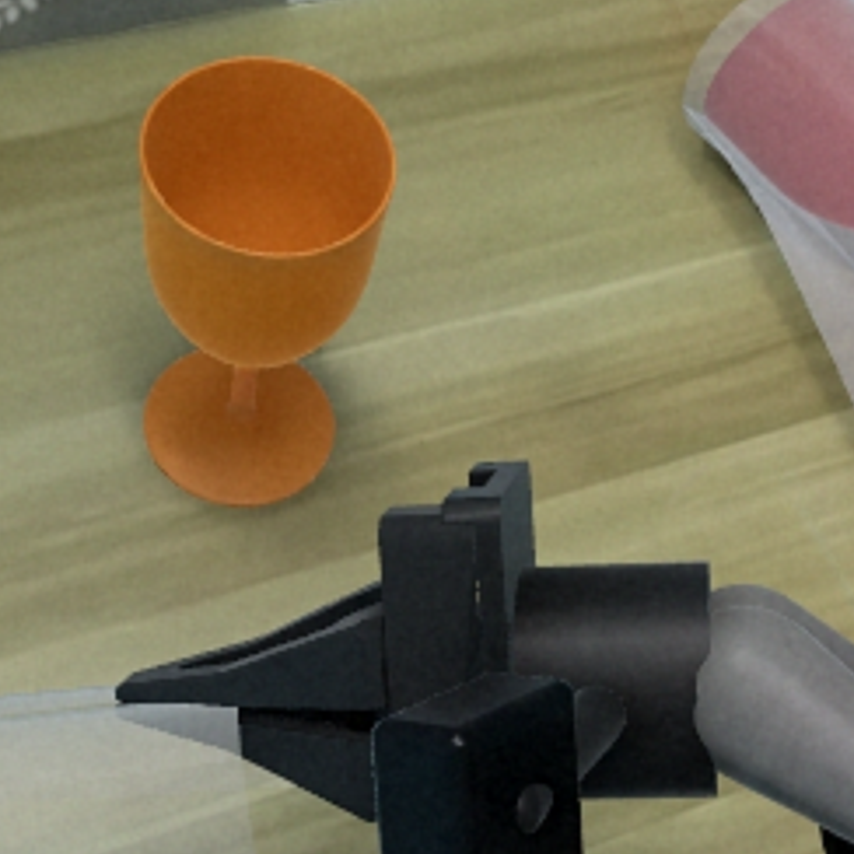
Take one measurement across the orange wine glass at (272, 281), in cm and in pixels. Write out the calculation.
True span ≈ 7.2 cm
Opposite edges: (151, 281), (367, 281)
Span in the image = 367 - 151 = 216 px
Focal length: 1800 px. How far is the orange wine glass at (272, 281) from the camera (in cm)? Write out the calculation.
Depth = focal length · true span / span in the image = 1800 · 7.2 / 216 = 60.0 cm
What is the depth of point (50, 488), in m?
0.694
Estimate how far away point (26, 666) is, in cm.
65.9
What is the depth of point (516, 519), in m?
0.428
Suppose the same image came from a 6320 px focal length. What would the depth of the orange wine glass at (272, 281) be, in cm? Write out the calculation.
Depth = focal length · true span / span in the image = 6320 · 7.2 / 216 = 210.7 cm
